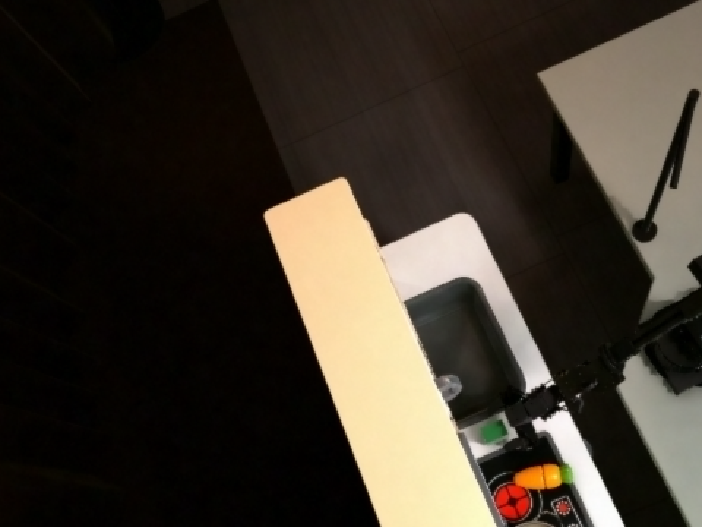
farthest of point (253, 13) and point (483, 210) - Point (253, 13)
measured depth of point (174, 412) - 6.7 feet
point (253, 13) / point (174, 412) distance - 3.9 feet
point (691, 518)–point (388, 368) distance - 2.2 feet
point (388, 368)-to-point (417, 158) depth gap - 3.8 feet
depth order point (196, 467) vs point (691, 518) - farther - Point (196, 467)
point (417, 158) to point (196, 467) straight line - 3.2 feet
